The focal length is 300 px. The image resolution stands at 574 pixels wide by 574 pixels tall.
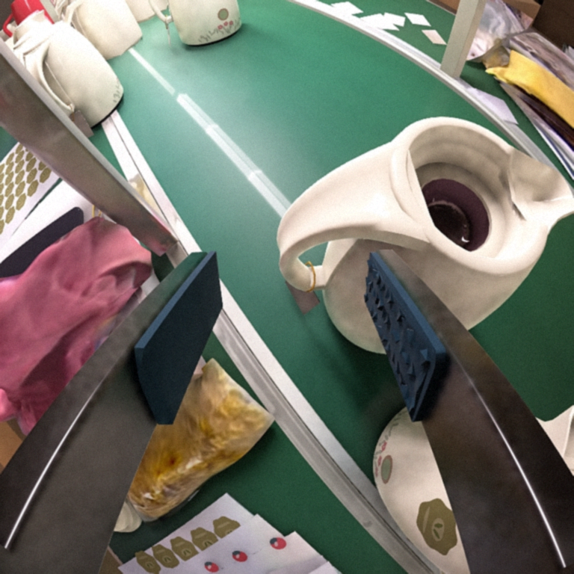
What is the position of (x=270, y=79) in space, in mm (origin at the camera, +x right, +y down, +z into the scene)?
(-27, -348, 416)

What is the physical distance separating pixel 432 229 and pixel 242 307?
242 mm

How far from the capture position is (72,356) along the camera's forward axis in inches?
7.14

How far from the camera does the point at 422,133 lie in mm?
124

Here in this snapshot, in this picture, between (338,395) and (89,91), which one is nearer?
(338,395)

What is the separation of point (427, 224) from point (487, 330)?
265 millimetres

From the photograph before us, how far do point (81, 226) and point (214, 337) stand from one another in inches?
7.10

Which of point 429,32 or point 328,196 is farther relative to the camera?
point 429,32

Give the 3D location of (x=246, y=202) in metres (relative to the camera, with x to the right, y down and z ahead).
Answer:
(-0.050, -0.104, 0.355)

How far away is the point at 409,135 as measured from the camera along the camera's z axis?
0.123 metres

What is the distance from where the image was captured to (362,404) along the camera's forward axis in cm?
28.6

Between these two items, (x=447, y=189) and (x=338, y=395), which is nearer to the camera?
(x=447, y=189)

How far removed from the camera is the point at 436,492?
133mm

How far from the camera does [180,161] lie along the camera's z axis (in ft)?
1.257

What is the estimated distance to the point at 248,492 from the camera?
0.883 ft

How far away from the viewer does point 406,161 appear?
12.0 centimetres

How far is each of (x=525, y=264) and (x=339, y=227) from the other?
8.8cm
